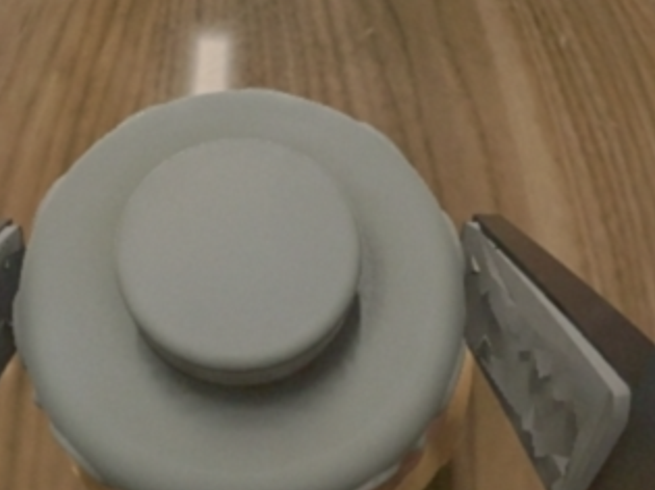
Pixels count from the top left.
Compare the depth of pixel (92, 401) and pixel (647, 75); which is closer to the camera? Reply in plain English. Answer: Of pixel (92, 401) and pixel (647, 75), the one in front from the camera's view is pixel (92, 401).
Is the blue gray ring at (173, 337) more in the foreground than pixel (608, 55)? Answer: Yep
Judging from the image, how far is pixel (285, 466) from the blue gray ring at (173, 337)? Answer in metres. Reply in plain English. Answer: The vector from pixel (285, 466) to the blue gray ring at (173, 337) has a length of 0.019 metres.
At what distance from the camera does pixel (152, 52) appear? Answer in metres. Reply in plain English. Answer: From the viewpoint of this photo, pixel (152, 52) is 0.144 metres away.
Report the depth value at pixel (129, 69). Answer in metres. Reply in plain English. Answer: The camera's distance to pixel (129, 69) comes out to 0.141 metres.
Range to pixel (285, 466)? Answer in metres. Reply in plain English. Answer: The z-distance from the camera to pixel (285, 466) is 0.053 metres.
